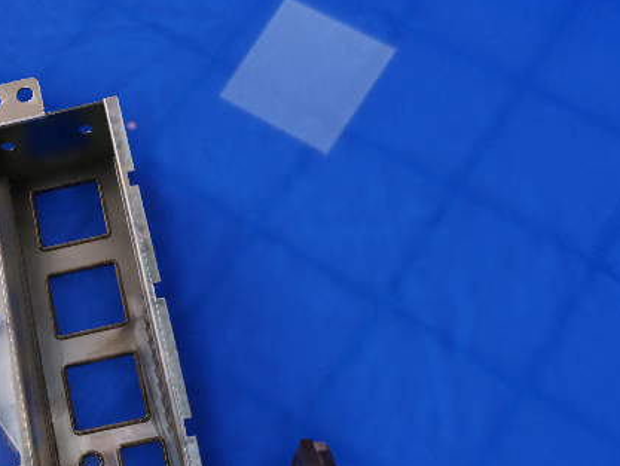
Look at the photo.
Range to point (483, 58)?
around 168 mm

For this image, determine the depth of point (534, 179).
around 156 mm

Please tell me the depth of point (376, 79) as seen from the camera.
around 161 mm

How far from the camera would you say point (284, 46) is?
around 161 mm

